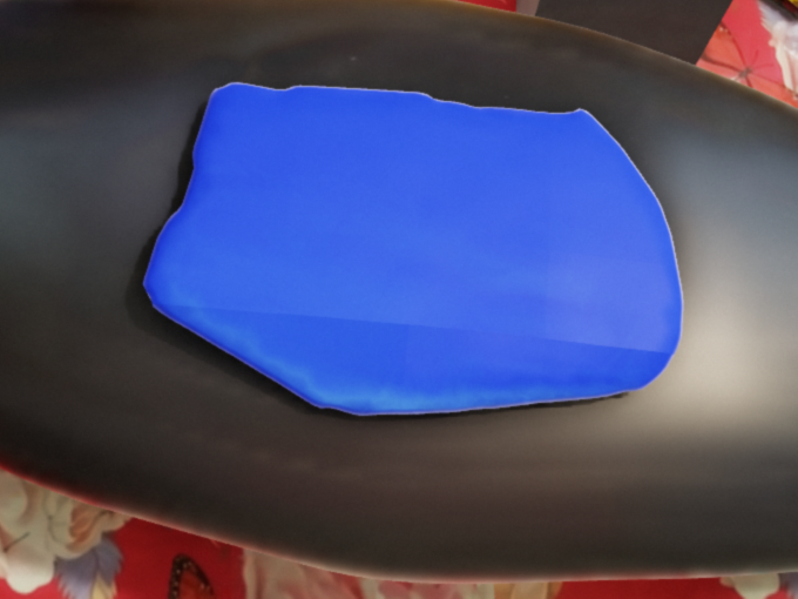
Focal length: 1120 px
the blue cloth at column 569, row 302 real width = 178mm.
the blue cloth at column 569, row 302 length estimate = 274mm.
